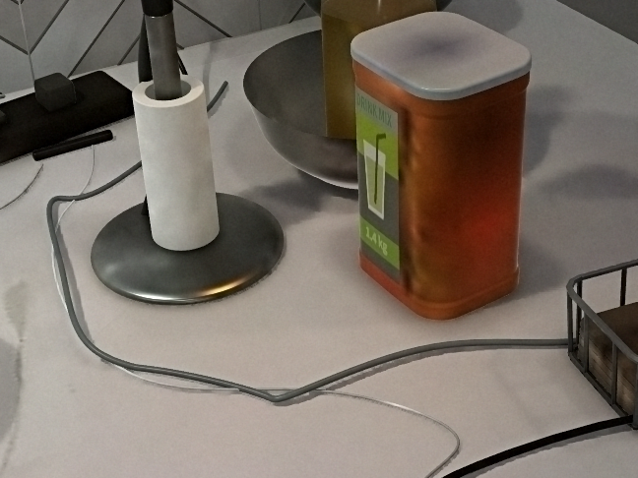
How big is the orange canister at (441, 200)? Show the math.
Physical size ≈ 25.8 cm
Opposite edges: (441, 12), (441, 319)
Apparent size = 319 − 12 = 307 px
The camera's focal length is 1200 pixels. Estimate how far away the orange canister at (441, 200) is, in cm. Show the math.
Depth = focal length × physical size / apparent size = 1200 × 25.8 / 307 = 100.8 cm
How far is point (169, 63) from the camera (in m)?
1.03
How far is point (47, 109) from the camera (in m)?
1.34
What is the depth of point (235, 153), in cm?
128.6
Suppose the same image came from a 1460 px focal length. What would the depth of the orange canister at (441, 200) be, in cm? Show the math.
Depth = focal length × physical size / apparent size = 1460 × 25.8 / 307 = 122.7 cm
